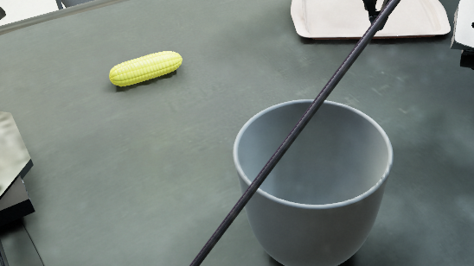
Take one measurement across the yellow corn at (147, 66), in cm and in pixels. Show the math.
Real size ~ 9.2 cm
Edge pixels: (110, 78), (181, 57)
Apparent size = sqrt((181 - 110)**2 + (78 - 57)**2) = 74 px
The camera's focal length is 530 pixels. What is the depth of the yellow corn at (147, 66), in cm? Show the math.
Distance from the camera = focal length * real size / apparent size = 530 * 9.2 / 74 = 65.9 cm
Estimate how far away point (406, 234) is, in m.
0.49
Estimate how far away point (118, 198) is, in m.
0.53
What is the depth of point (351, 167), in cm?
48.2
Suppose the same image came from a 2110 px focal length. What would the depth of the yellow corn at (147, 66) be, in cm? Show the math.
Distance from the camera = focal length * real size / apparent size = 2110 * 9.2 / 74 = 262.3 cm
